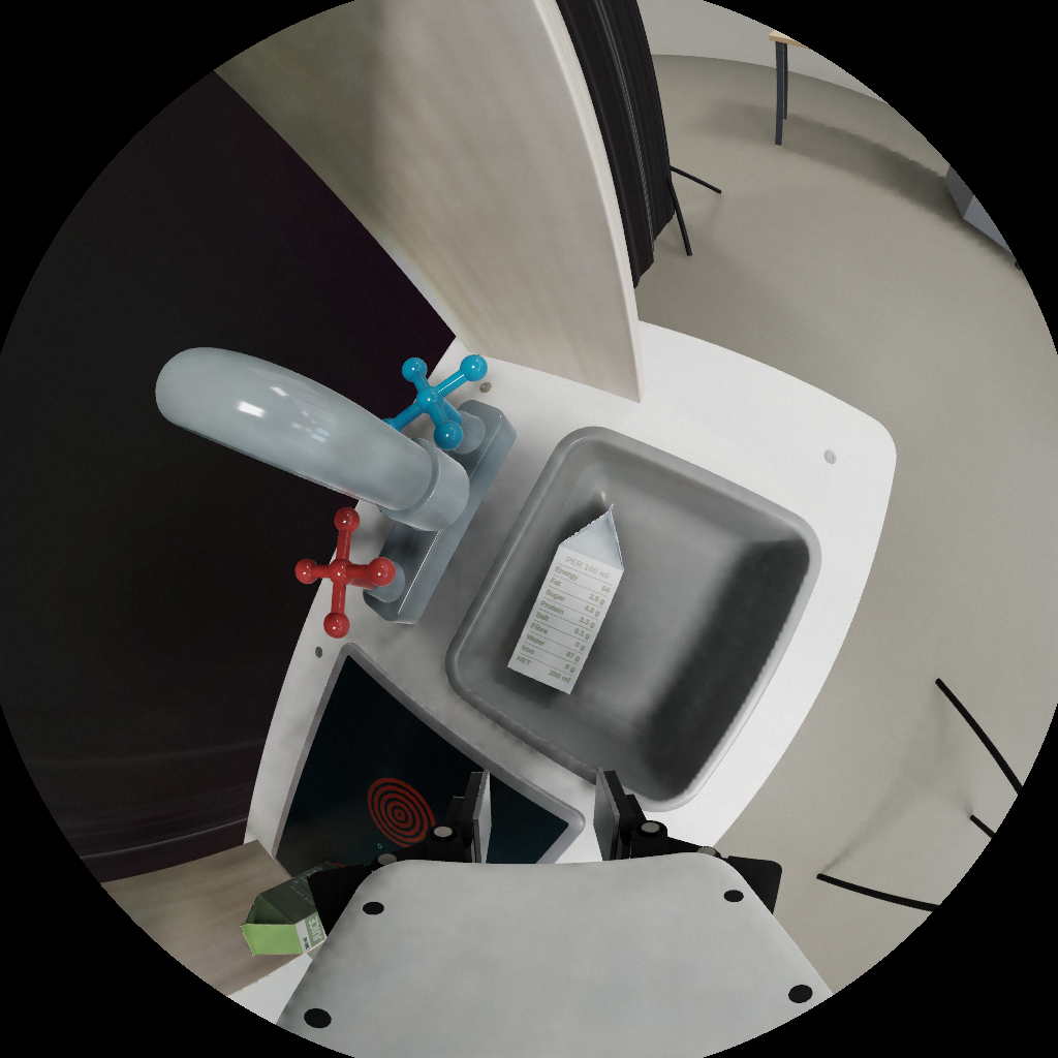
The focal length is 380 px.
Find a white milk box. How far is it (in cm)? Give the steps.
Position in the image: (591, 577)
Opposite edges: (539, 680), (611, 511)
Apparent span = √((611 − 539)² + (680 − 511)²) = 184 px
Actual span ≈ 10.2 cm
Depth = focal length × actual span ÷ apparent span = 380 × 10.2 ÷ 184 = 21.1 cm
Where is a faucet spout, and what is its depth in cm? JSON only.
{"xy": [292, 417], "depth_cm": 5.5}
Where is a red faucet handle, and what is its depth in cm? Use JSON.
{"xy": [334, 626], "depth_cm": 14.8}
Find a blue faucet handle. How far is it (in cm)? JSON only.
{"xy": [447, 430], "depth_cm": 14.7}
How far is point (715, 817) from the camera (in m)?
0.135
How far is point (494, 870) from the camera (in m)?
0.069
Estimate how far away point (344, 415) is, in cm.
6.2
